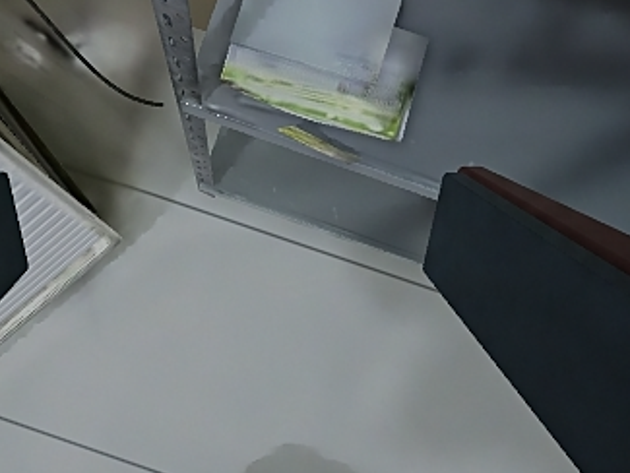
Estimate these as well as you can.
What's the camera's distance to the thin pale rectangular slab at x=361, y=10 (millimeters)? Format: JSON

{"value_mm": 702}

The spot at pixel x=409, y=70 is how far from the camera (millimeters)? Format: JSON

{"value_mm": 707}

Is the spot at pixel x=504, y=320 nearer to the point the photo was taken from than the spot at pixel x=254, y=0? Format: JSON

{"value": true}

What distance separates the spot at pixel x=342, y=39 from the camera (millimeters)? Format: JSON

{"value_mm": 689}

If you measured straight from the spot at pixel x=342, y=39 to the thin pale rectangular slab at x=361, y=10 with a ruler, what would you get (millimeters)? Format: JSON

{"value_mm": 45}

